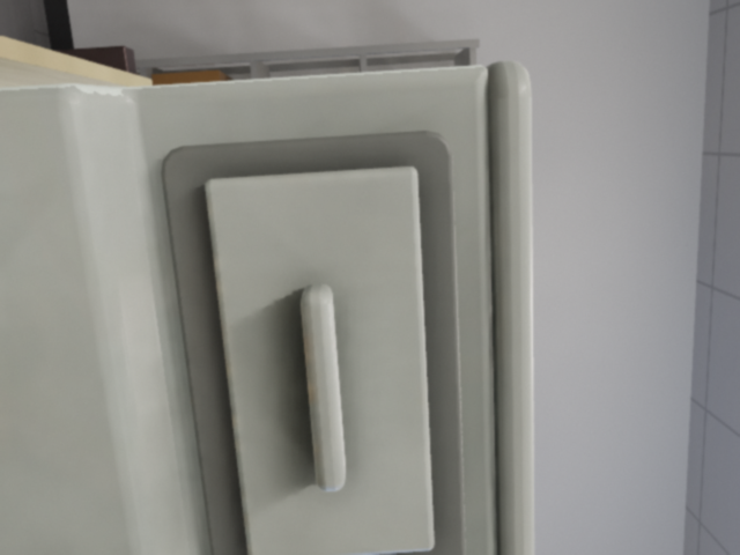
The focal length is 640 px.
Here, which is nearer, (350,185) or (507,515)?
(350,185)

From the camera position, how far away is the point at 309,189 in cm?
14.8

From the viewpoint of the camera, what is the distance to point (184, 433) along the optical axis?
0.168m

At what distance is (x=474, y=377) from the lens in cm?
16.7

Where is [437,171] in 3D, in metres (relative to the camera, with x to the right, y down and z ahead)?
(0.016, -0.025, 0.152)

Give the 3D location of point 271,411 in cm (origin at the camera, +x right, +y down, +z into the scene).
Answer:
(-2.4, 3.3, 15.9)

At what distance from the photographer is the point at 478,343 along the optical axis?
0.165 m

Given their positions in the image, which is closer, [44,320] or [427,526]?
[44,320]

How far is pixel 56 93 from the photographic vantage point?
0.133m

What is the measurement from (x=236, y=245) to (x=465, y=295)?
58mm

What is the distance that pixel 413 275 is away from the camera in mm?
153

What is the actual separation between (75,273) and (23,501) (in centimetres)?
5.8

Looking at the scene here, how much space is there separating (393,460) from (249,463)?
0.120 feet

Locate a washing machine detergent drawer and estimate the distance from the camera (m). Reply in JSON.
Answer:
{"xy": [294, 406], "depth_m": 0.159}

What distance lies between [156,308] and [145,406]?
2.4 centimetres

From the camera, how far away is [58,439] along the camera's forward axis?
14.9 centimetres

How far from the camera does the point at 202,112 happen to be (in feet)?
0.494
